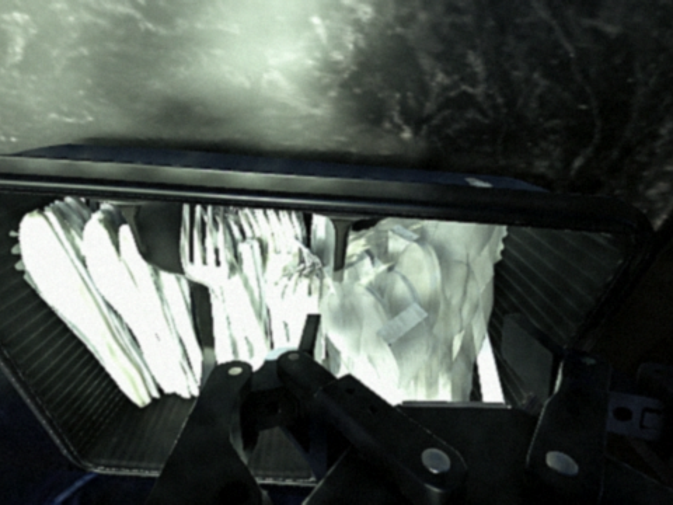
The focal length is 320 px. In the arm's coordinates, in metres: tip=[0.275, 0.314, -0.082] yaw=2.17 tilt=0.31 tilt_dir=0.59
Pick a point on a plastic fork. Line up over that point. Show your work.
Plastic fork: at (204, 274)
Going straight down, the gripper lands at: (403, 314)
Error right in the picture ≈ -0.107 m
Error up in the picture ≈ 0.020 m
Picture right, in the arm's axes = (cos(yaw), sin(yaw)) = (cos(2.17), sin(2.17)) = (-0.564, 0.826)
Picture up, in the arm's axes = (-sin(yaw), cos(yaw)) = (-0.826, -0.564)
Move = error right · picture right + error up · picture up = -0.107 · (-0.564, 0.826) + 0.020 · (-0.826, -0.564) = (0.044, -0.100) m
Goal = tip + move = (0.275, 0.314) + (0.044, -0.100) = (0.319, 0.214) m
Length of the move = √(0.044² + (-0.100)²) = 0.109 m
Already lined up (within 0.02 m)? 0.109 ≥ 0.02, so no
